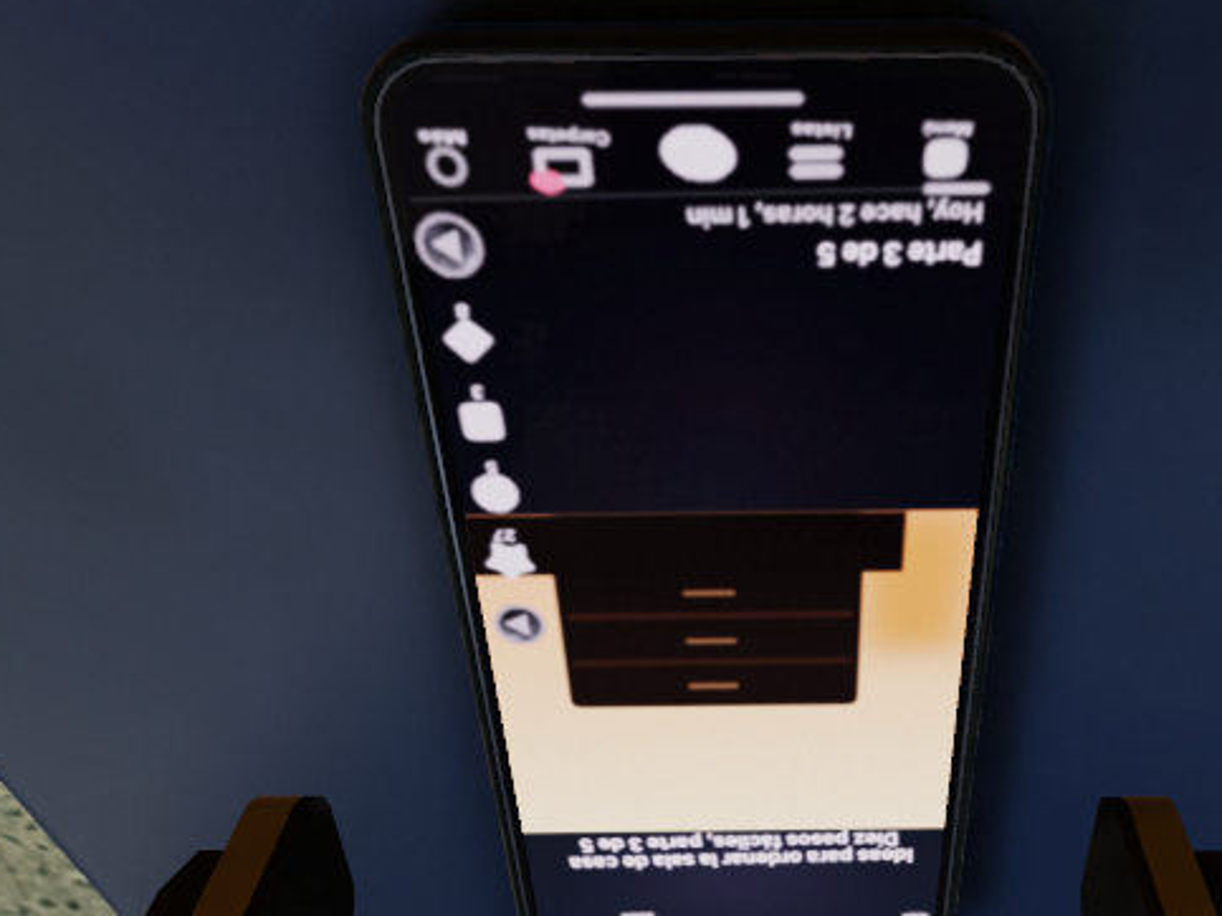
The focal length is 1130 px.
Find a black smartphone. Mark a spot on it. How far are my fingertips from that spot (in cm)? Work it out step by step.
Where the fingertips would meet: pixel (717, 805), depth ≈ 13.4 cm
Black smartphone: pixel (661, 651), depth ≈ 16.4 cm
Ahead = object depth − fingertip depth = 16.4 − 13.4 = 3.0 cm
Right of the fingertips ≈ -1.0 cm
Down from the fingertips ≈ -1.3 cm
Straight-line distance = √(ahead² + right² + down²) = √(3.0² + (-1.0)² + (-1.3)²) = 3.4 cm
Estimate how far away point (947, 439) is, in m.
0.15
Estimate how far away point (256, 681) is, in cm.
18.1
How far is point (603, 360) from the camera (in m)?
0.14
